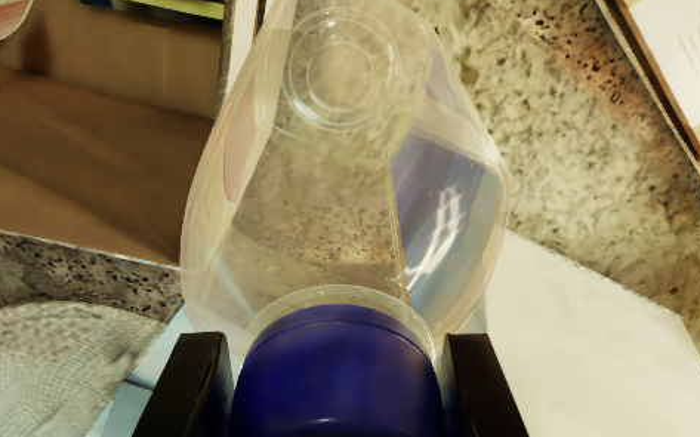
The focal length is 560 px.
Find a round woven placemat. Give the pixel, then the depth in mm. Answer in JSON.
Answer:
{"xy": [9, 357], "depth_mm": 546}

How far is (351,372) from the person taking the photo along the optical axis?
0.067 meters

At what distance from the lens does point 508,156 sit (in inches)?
22.05

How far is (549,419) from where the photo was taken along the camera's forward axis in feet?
1.040

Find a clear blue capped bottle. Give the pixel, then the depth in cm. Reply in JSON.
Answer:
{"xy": [292, 217], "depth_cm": 9.0}

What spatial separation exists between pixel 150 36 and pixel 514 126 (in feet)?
1.108

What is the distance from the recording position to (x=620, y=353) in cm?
43.9

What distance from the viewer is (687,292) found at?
2.052 ft

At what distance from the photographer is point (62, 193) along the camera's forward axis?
1.186ft

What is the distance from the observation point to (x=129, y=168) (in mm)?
416

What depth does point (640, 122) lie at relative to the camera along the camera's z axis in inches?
21.26

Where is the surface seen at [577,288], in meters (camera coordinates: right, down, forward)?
(0.212, 0.069, 0.516)

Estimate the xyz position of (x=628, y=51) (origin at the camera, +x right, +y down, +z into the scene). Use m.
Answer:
(0.223, -0.128, 0.472)

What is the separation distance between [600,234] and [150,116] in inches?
18.15
